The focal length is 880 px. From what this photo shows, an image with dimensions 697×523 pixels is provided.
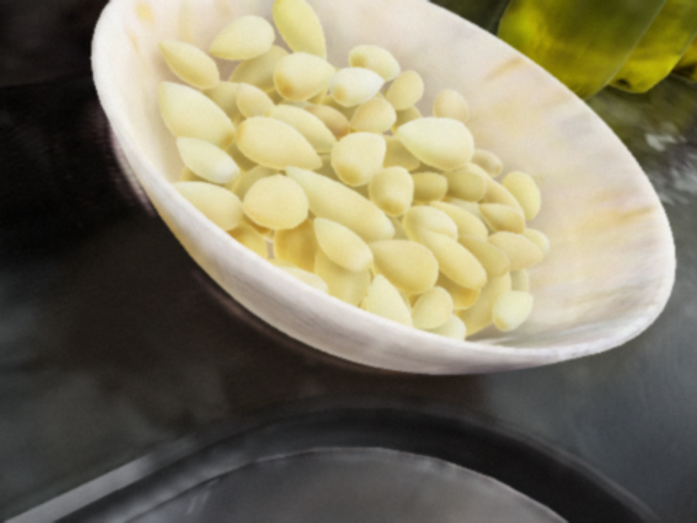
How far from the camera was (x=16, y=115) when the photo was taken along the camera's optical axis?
269mm

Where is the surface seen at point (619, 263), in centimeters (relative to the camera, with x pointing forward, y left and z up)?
(24.7, -7.7, -0.1)

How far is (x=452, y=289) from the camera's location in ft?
0.77

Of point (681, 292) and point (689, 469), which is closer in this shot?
point (689, 469)

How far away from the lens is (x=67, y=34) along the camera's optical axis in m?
0.28

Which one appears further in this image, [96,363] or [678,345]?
[678,345]

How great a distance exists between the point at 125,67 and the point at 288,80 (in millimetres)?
52

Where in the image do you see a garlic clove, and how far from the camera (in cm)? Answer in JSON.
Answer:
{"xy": [405, 90], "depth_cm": 28.2}

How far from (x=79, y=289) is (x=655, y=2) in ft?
0.92

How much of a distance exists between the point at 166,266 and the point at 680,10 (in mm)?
302

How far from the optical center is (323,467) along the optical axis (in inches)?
10.03

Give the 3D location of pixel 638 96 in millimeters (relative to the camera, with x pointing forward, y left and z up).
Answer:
(468, -155, 88)

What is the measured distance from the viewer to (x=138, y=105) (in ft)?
0.74

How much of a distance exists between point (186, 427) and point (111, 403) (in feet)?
0.06

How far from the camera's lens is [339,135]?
253 mm

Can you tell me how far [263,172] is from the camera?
0.23m

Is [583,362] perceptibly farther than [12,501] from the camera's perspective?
Yes

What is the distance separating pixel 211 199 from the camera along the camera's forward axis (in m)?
0.21
